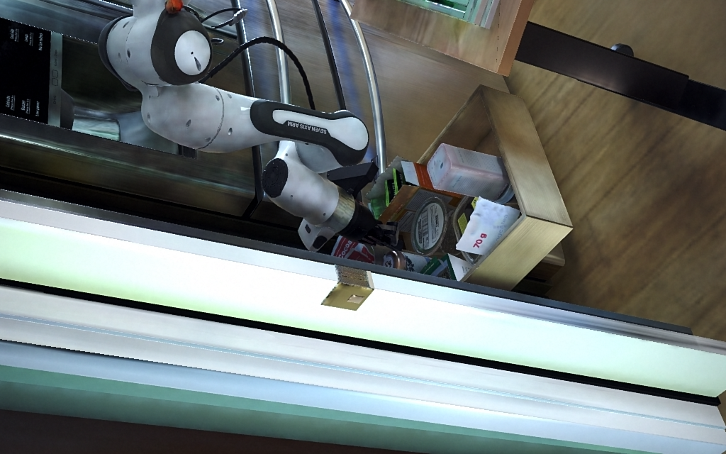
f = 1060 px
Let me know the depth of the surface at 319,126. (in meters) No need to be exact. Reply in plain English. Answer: Depth: 1.9m.
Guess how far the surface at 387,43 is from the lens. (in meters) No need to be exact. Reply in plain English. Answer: Maybe 2.8m.
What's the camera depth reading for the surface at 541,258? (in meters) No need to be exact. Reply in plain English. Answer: I'd estimate 1.9m.
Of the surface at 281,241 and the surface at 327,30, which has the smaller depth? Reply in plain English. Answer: The surface at 281,241 is closer.
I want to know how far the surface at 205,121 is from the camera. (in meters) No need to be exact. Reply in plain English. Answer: I'd say 1.7m.
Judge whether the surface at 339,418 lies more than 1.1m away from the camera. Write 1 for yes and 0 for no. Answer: 1
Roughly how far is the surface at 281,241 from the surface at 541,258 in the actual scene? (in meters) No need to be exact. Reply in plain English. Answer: Estimated: 0.6m.
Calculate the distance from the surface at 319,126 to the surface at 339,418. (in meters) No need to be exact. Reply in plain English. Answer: About 0.5m, straight-line.
